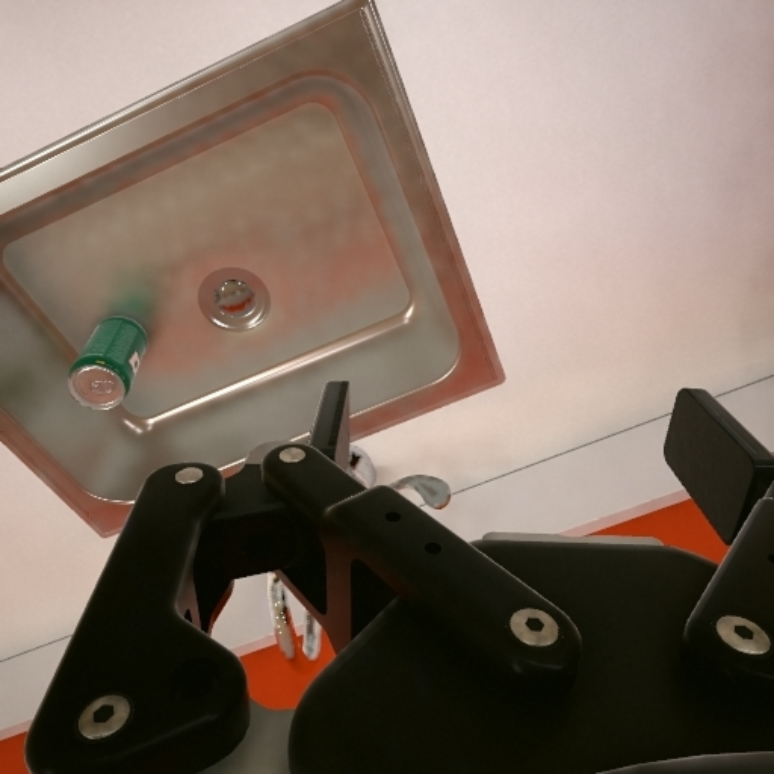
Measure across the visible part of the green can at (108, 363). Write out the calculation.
True size ≈ 5.5 cm
Endpoints: (83, 348), (134, 378)
Apparent size = √((134 − 83)² + (378 − 348)²) = 59 px
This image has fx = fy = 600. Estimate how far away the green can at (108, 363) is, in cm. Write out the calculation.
Distance = focal length × true size ÷ apparent size = 600 × 5.5 ÷ 59 = 55.9 cm
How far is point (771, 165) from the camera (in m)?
0.520
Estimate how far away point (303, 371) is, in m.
0.691
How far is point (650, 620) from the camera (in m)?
0.084
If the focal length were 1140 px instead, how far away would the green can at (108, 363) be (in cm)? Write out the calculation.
Distance = focal length × true size ÷ apparent size = 1140 × 5.5 ÷ 59 = 106.3 cm
